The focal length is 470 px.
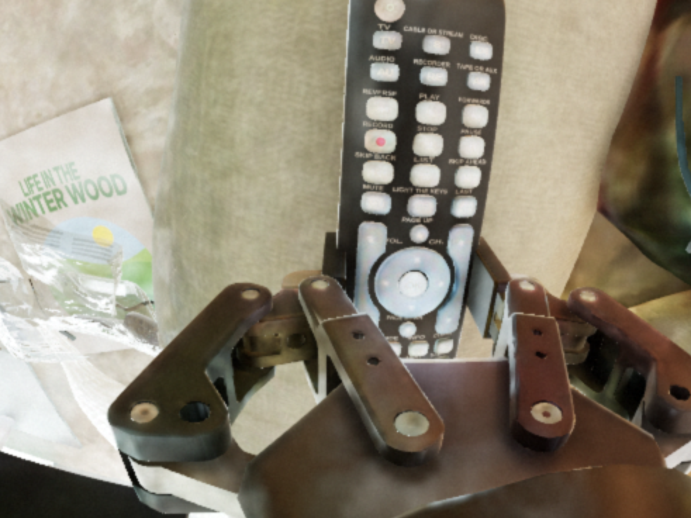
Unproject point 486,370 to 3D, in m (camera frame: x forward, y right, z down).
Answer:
(0.098, 0.031, 0.025)

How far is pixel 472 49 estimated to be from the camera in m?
0.12

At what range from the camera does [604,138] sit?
0.21 metres

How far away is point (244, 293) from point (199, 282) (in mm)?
143

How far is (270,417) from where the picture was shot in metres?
0.28

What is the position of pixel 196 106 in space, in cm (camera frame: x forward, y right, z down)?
(21.3, -7.4, -7.4)

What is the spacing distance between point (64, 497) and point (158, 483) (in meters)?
0.41

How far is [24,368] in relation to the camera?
1.457 feet

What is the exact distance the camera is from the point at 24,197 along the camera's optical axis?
0.34 m

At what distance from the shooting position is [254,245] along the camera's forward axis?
0.22 meters

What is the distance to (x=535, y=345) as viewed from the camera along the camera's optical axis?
3.78 inches

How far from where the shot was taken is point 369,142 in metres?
0.14

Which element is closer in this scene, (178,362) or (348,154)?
(178,362)

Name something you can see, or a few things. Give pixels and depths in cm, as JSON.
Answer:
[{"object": "clear wrapper", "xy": [62, 261], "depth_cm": 31.5}, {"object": "black tv remote", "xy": [449, 52], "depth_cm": 12.5}]

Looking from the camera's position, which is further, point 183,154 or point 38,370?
point 38,370

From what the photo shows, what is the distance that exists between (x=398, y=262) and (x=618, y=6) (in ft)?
0.54

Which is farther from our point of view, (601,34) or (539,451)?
(601,34)

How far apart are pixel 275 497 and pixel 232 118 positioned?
171 millimetres
